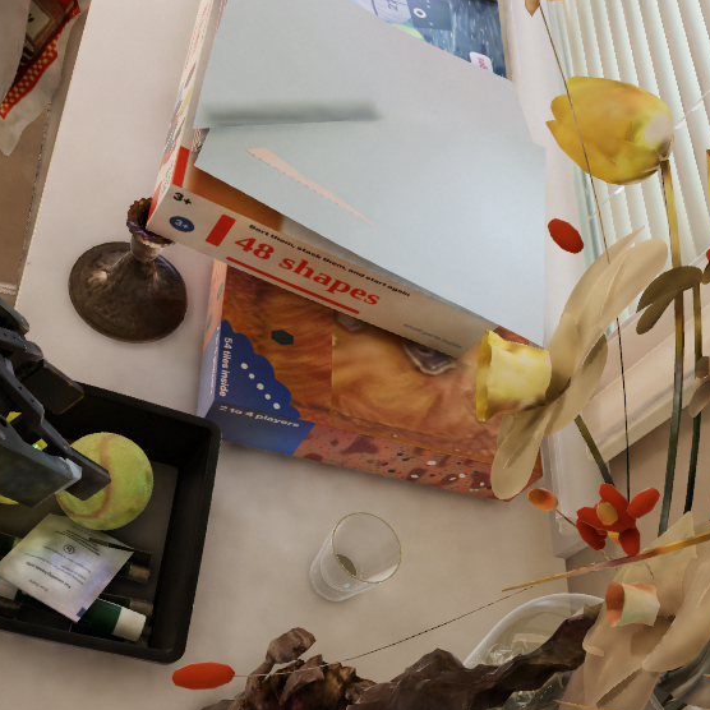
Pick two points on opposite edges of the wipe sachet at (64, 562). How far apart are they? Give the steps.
True size: about 6.2 cm
Endpoints: (24, 538), (105, 586)
Apparent size = sqrt((105 - 24)^2 + (586 - 538)^2) = 94 px
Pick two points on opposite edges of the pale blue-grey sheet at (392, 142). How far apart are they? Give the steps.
True size: about 29.5 cm
Endpoints: (213, 44), (545, 226)
Apparent size = sqrt((545 - 213)^2 + (226 - 44)^2) = 379 px
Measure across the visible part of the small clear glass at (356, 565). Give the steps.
True size: about 4.9 cm
Endpoints: (335, 523), (368, 589)
Apparent size = sqrt((368 - 335)^2 + (589 - 523)^2) = 74 px
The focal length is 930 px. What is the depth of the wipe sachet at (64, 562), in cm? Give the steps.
Distance from the camera = focal length * true size / apparent size = 930 * 6.2 / 94 = 61.3 cm
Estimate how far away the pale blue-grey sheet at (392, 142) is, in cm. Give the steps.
Distance from the camera = focal length * true size / apparent size = 930 * 29.5 / 379 = 72.4 cm
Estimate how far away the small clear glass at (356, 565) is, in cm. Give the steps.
Distance from the camera = focal length * true size / apparent size = 930 * 4.9 / 74 = 61.6 cm
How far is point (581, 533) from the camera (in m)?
0.28
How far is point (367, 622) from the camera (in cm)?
66.3
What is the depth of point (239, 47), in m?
0.67
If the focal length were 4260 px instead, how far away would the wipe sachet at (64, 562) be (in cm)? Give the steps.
Distance from the camera = focal length * true size / apparent size = 4260 * 6.2 / 94 = 281.0 cm
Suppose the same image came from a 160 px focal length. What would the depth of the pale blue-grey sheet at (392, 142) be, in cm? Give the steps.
Distance from the camera = focal length * true size / apparent size = 160 * 29.5 / 379 = 12.5 cm
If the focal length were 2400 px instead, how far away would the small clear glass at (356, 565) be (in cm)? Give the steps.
Distance from the camera = focal length * true size / apparent size = 2400 * 4.9 / 74 = 158.9 cm
